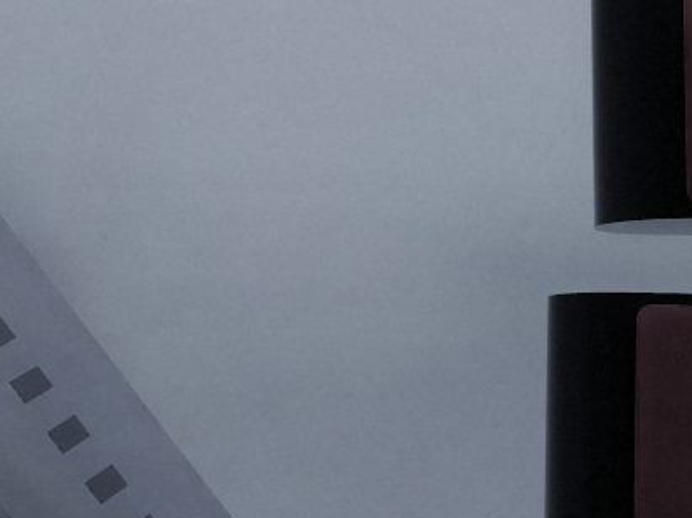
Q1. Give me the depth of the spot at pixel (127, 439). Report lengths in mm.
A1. 128 mm

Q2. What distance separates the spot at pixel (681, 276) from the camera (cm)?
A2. 24.3 cm

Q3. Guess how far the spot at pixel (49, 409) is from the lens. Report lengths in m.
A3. 0.125 m

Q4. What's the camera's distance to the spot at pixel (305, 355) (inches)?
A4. 9.1 in

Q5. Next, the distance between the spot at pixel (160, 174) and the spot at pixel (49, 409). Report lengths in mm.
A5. 92 mm

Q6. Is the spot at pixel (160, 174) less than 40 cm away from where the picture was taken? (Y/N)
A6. Y

